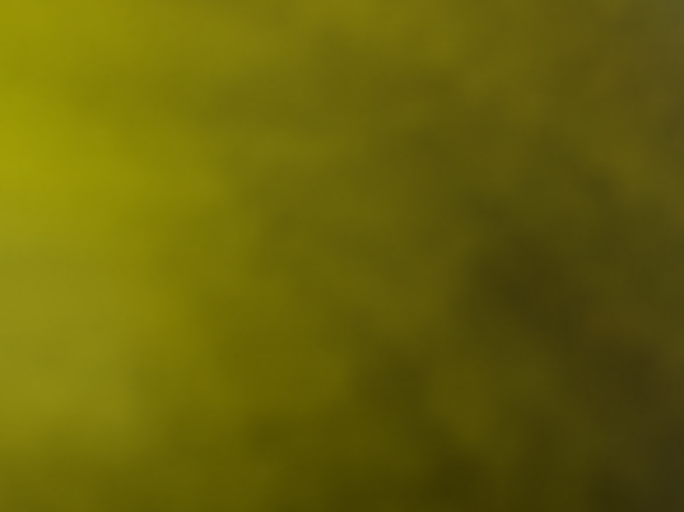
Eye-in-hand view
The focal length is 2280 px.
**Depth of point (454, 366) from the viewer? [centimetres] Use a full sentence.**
Point (454, 366) has a depth from the camera of 6 centimeters.

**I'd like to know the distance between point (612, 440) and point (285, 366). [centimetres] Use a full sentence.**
The vector from point (612, 440) to point (285, 366) has a length of 1 centimeter.

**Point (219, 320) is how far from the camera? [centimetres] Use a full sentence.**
From where the picture was taken, point (219, 320) is about 5 centimeters away.

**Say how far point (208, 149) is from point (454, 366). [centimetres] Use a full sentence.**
Measured point to point, point (208, 149) and point (454, 366) are 1 centimeter apart.

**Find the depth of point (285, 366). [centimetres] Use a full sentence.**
The scene depth at point (285, 366) is 6 centimeters.

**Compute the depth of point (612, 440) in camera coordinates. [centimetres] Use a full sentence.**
The scene depth at point (612, 440) is 6 centimeters.

